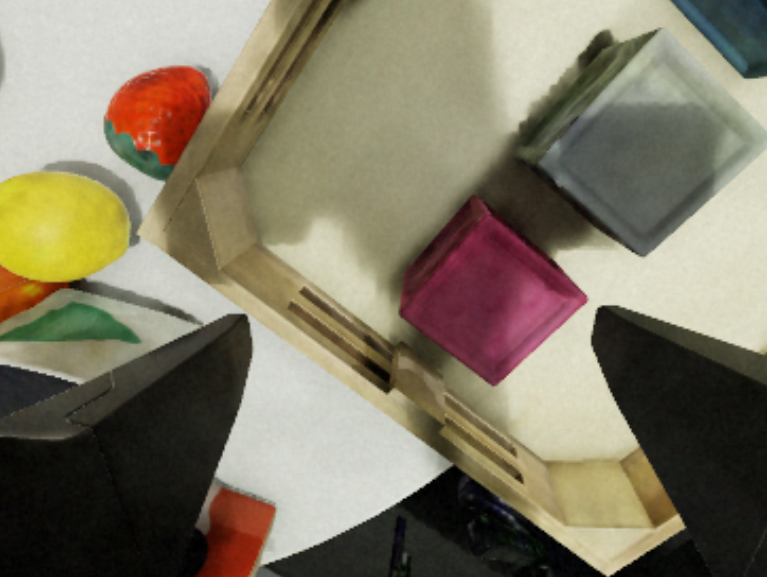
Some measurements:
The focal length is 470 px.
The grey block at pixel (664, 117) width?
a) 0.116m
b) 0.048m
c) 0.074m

c

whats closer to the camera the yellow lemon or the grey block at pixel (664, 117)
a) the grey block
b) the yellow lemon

a

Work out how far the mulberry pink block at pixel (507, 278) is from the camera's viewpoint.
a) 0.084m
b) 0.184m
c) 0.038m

b

